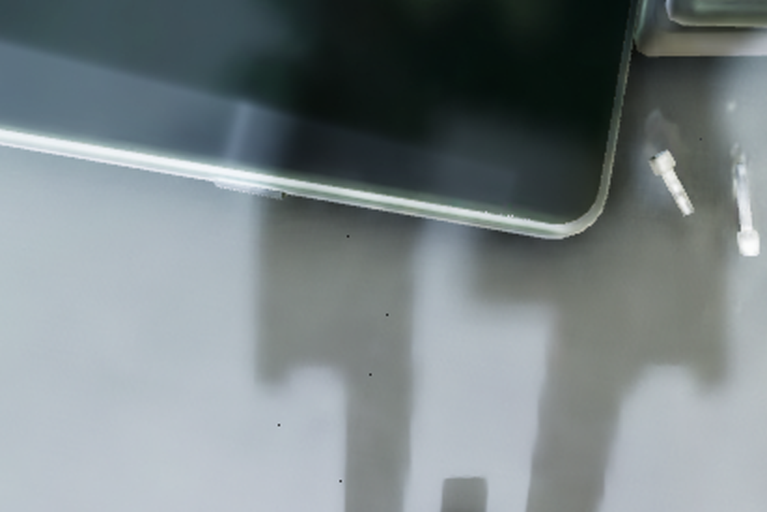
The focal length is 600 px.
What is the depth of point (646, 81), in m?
0.14
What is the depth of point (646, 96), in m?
0.14
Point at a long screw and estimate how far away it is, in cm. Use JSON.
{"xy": [753, 247], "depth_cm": 13.5}
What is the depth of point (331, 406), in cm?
14.2
